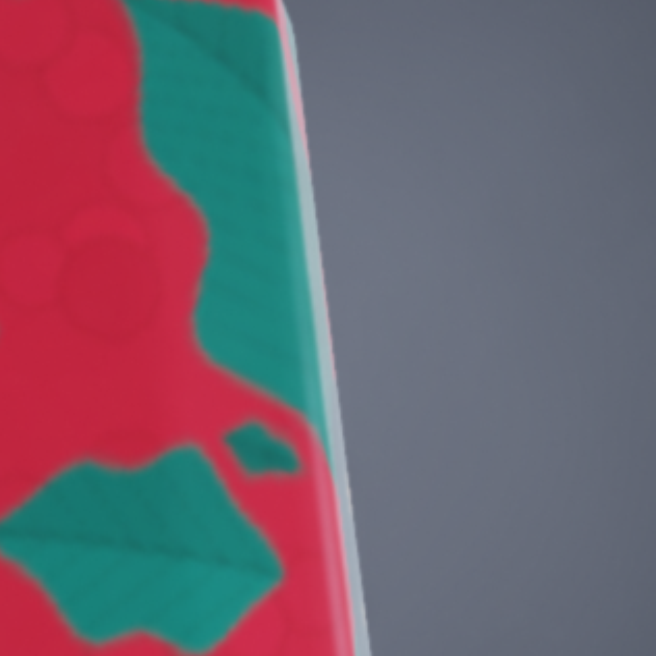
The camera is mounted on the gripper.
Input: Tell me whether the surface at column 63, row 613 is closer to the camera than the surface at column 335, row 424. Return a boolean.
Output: True
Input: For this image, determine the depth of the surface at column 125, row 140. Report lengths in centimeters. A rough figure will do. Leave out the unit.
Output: 15
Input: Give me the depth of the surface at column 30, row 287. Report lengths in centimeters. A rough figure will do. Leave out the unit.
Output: 14
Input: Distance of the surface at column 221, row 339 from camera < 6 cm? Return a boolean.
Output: False
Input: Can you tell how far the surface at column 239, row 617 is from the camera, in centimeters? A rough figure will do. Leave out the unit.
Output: 15
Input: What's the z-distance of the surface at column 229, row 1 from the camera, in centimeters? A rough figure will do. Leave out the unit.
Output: 16
